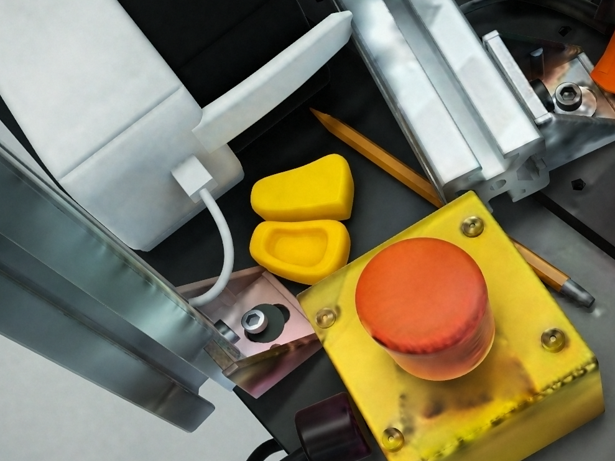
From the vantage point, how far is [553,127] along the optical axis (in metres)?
0.333

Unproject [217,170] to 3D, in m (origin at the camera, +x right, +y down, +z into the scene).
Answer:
(-0.038, -0.025, 0.384)

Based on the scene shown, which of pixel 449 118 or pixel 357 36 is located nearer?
pixel 449 118

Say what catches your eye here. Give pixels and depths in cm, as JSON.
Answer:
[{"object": "yellow toy", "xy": [301, 262], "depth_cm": 38.0}, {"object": "pencil", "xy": [422, 183], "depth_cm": 37.9}, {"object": "yellow emergency stop box", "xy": [433, 376], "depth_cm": 27.9}]

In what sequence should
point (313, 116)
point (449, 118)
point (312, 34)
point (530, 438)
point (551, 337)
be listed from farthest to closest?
point (313, 116) → point (312, 34) → point (449, 118) → point (530, 438) → point (551, 337)

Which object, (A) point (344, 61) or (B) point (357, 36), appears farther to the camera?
(A) point (344, 61)

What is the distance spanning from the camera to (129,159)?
0.349 meters

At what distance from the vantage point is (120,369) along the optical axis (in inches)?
12.13

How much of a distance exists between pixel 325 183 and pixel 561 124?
0.323 feet

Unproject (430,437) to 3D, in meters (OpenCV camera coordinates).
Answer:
(0.038, 0.064, 0.288)

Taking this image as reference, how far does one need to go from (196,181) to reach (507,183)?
0.389 feet

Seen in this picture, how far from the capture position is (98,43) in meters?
0.357

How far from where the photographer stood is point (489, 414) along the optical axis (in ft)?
0.938

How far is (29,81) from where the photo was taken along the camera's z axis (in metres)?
0.359

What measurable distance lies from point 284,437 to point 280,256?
0.075 m

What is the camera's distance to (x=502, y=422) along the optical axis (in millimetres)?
287

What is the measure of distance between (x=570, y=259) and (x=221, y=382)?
144mm

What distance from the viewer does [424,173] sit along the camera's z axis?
0.389 meters
